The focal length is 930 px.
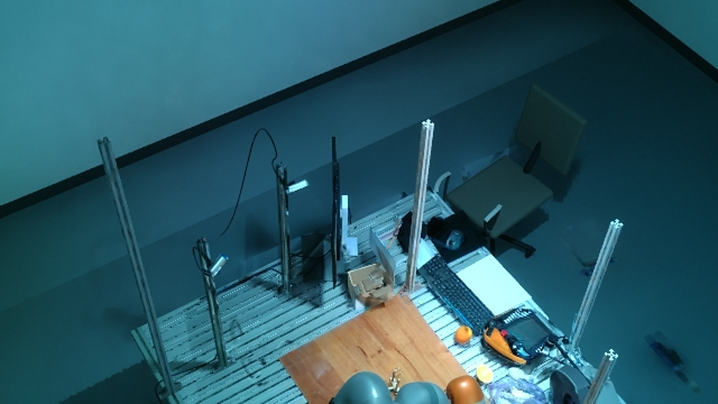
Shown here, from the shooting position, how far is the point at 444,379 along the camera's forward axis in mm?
3673

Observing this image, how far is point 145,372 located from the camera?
4.507 meters

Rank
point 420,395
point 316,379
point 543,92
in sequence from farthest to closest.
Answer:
point 543,92 → point 316,379 → point 420,395

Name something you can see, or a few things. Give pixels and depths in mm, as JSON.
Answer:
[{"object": "white paper sheet", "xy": [487, 281], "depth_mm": 3986}, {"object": "black keyboard", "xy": [433, 271], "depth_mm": 3991}, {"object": "screen", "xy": [324, 271], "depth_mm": 3987}, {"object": "open cardboard box", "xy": [361, 286], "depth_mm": 3815}]

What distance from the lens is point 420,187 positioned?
3405 millimetres

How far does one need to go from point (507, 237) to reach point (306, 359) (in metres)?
1.659

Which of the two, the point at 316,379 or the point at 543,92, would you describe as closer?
the point at 316,379

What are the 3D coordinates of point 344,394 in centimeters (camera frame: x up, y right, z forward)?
(-59.9, -4.4, 289.8)

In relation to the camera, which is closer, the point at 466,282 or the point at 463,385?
the point at 463,385

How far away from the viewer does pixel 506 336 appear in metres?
3.667

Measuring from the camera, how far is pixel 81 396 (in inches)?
173.79

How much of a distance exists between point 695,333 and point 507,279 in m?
1.335

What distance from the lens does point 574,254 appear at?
5.028m

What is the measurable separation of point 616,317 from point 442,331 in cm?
136.8

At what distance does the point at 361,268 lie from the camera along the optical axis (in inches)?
152.86

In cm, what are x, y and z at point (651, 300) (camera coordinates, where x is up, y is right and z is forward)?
(-51.1, 152.3, 484.7)

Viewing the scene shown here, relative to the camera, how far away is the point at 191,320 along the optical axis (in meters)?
3.827

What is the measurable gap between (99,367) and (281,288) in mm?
1193
